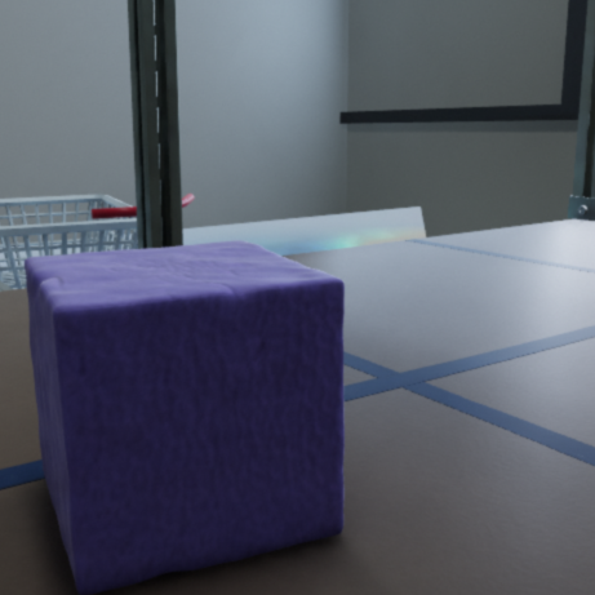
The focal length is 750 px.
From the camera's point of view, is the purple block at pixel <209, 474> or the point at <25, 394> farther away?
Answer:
point at <25, 394>
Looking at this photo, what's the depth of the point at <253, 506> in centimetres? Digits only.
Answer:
16.0
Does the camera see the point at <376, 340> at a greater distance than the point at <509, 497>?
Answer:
yes
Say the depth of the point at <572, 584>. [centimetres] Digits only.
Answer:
15.6
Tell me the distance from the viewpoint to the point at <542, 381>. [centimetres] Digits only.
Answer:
27.7
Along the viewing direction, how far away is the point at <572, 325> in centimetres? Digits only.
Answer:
35.2
